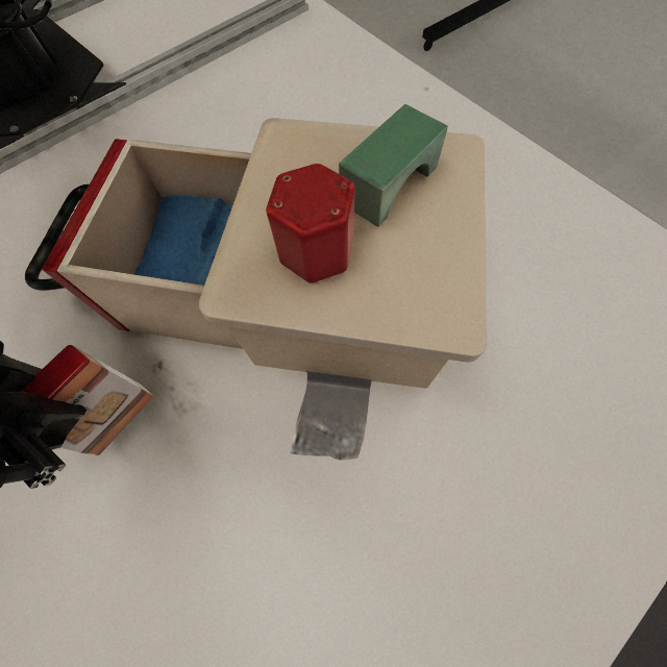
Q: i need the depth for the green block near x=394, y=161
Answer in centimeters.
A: Close to 20.0 cm.
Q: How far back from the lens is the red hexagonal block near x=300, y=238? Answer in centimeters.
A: About 17.1 cm.
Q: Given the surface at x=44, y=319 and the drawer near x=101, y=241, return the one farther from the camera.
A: I think the surface at x=44, y=319.
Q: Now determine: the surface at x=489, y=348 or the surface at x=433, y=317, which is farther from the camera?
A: The surface at x=489, y=348, by depth.
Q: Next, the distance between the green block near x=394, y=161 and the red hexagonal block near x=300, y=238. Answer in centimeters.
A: Roughly 7.2 cm in a straight line.
